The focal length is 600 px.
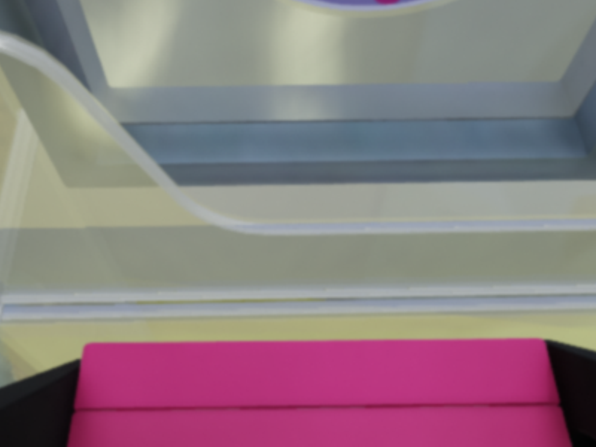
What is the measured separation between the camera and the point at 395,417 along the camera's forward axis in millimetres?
82

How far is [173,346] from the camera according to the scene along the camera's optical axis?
0.281 feet

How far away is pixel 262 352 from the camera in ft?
0.282

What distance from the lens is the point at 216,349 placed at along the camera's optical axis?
0.086 metres

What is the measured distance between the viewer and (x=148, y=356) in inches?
3.34

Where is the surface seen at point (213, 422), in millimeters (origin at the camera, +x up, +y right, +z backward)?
(-27, -11, -81)

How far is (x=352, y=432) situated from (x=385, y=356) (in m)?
0.012

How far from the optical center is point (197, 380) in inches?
3.28

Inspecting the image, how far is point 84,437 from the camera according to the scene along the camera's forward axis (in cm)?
7.9

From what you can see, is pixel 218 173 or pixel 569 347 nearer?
pixel 569 347

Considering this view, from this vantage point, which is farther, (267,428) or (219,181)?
(219,181)

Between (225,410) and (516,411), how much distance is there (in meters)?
0.039

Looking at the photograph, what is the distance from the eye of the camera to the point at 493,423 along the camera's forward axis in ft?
0.270

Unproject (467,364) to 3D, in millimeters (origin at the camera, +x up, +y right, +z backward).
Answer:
(-20, 24, -86)

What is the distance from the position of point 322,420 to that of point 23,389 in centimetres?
3.8

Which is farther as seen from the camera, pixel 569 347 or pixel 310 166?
pixel 310 166

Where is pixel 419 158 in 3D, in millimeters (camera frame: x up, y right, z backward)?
(12, 22, -110)

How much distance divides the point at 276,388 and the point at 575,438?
4.1 centimetres

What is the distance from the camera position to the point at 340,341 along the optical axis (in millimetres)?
87

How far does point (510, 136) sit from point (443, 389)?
0.171 feet

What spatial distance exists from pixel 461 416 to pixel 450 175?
0.157 ft
